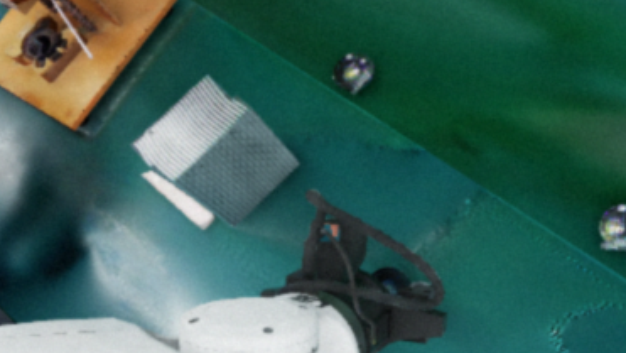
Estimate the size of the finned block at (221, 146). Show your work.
Physical span ≈ 9.3 cm
Edge pixels: (179, 189), (256, 112)
Apparent span = sqrt((256 - 179)^2 + (189 - 112)^2) = 109 px
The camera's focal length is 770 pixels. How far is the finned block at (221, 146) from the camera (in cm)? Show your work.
Distance = focal length * physical span / apparent span = 770 * 9.3 / 109 = 65.7 cm
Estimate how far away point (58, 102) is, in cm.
82.7
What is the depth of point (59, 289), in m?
0.77
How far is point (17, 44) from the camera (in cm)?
84.4
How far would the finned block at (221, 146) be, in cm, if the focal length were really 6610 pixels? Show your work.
Distance = focal length * physical span / apparent span = 6610 * 9.3 / 109 = 564.0 cm
